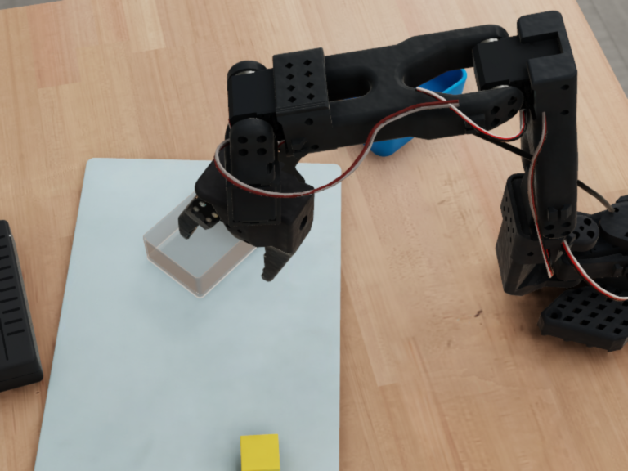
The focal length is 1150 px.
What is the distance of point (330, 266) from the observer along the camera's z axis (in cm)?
83.6

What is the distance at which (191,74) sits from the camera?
37.41 inches

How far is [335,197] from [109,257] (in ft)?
0.57

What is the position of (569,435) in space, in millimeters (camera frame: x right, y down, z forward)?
(170, 133, 768)

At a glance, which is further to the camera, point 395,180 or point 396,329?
point 395,180

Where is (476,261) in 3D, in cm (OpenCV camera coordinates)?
(11.9, 1.9, 84.7)

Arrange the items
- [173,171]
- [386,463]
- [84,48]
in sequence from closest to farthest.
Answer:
[386,463]
[173,171]
[84,48]

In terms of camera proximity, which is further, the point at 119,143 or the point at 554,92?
the point at 119,143

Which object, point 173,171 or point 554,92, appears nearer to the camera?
point 554,92

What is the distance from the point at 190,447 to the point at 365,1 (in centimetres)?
44.1

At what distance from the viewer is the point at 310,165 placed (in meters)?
0.89

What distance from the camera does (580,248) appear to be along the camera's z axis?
75.4 centimetres

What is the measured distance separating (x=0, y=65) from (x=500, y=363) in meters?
0.48

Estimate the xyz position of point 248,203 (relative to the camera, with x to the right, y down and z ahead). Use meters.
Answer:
(-0.037, -0.018, 0.647)

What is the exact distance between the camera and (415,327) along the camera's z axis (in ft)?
2.67

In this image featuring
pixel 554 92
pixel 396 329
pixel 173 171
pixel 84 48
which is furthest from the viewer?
pixel 84 48

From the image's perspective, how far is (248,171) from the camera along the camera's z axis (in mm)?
629

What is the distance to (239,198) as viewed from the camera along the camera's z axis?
642 mm

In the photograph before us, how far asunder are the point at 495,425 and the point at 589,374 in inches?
3.11

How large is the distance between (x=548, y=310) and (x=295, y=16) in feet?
1.18

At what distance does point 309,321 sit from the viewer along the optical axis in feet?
2.65

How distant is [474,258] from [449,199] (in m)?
0.06

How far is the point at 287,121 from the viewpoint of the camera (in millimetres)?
608
